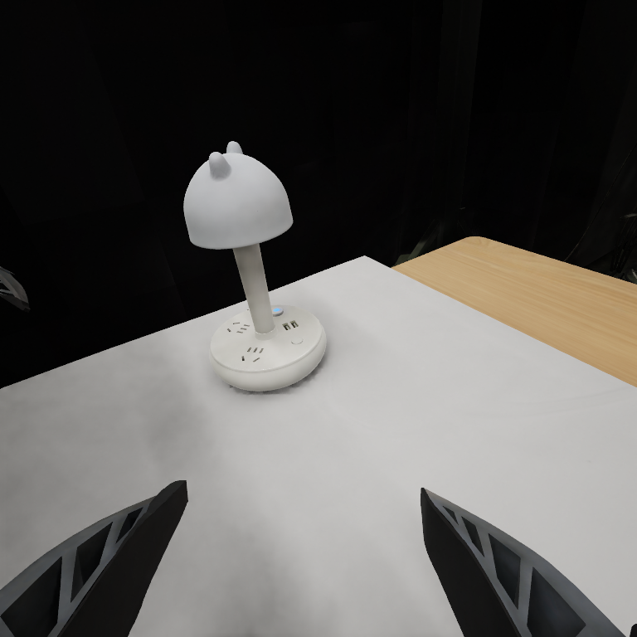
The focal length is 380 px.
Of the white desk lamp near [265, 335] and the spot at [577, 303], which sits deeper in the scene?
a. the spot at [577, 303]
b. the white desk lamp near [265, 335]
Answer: a.
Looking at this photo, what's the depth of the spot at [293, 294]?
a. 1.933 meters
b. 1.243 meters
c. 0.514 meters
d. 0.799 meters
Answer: c.
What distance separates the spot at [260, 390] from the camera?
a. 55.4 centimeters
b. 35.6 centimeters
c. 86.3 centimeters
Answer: b.
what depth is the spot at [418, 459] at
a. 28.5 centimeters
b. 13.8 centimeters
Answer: a.
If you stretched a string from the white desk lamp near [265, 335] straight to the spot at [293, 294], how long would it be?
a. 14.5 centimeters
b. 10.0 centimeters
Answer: a.
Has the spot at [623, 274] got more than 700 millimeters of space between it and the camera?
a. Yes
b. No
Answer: a.
